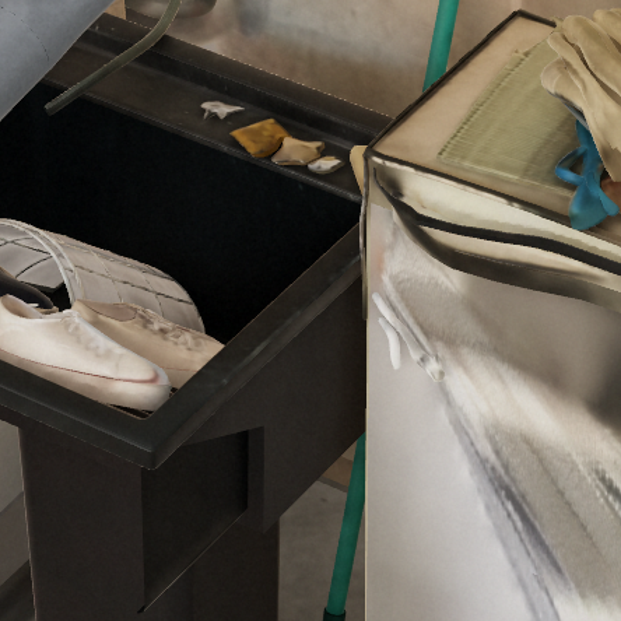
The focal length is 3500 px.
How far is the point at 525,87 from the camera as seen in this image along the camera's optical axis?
366.8cm

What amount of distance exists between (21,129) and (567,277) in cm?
80.3

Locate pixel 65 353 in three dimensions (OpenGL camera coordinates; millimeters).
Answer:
(-248, -43, -3532)

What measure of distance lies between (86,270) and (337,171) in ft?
0.984

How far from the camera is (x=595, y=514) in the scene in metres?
3.678

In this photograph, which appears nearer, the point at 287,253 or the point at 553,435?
the point at 553,435

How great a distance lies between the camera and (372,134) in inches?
151.50

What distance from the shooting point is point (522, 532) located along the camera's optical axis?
12.323ft

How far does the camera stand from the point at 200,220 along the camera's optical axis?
3.950 meters

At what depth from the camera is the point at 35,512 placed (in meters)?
4.026

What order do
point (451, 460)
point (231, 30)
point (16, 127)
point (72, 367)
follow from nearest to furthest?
point (72, 367) < point (451, 460) < point (16, 127) < point (231, 30)

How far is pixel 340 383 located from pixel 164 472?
1.056 feet

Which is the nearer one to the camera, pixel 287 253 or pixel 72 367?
pixel 72 367

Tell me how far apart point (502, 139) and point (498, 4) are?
0.524 metres

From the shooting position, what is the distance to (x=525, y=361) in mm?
3617

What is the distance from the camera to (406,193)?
3587 millimetres

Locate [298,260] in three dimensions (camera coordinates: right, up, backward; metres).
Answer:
(-0.013, 0.055, -3.897)

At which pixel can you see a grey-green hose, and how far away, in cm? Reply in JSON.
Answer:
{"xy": [98, 77], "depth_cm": 388.1}
